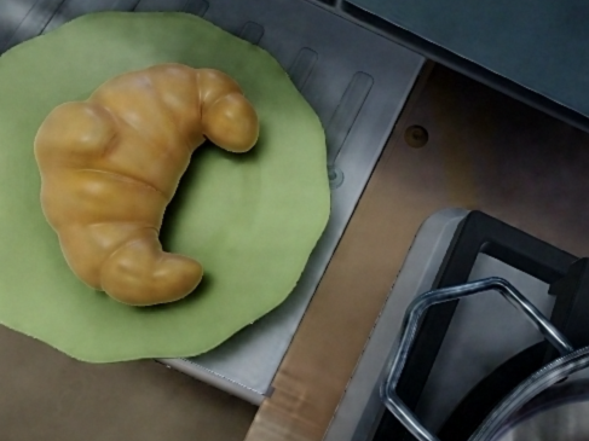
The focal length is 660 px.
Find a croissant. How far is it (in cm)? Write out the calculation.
Position in the image: (115, 164)
Endpoints: (87, 284), (176, 62)
Apparent size = sqrt((176 - 87)^2 + (284 - 62)^2) = 239 px
Actual size ≈ 5.9 cm
Distance = focal length * actual size / apparent size = 660 * 5.9 / 239 = 16.3 cm
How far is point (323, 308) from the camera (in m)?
0.181
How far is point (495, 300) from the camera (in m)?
0.176
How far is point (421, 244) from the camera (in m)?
0.181
